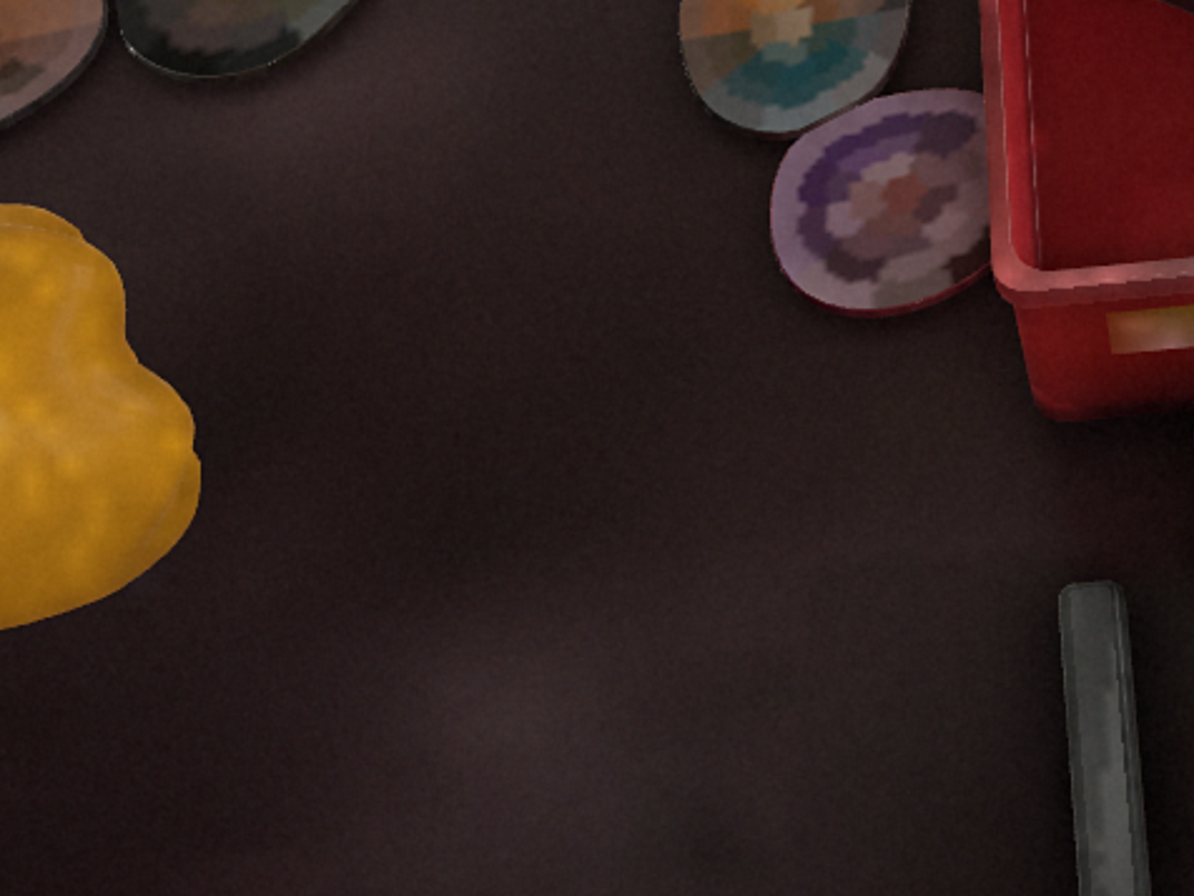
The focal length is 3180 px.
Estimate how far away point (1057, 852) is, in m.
0.646
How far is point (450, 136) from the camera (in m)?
0.777
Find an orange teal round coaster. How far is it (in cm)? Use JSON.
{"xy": [803, 28], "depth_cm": 77.2}
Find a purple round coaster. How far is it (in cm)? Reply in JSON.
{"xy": [851, 232], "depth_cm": 73.6}
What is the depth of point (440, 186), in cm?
76.9
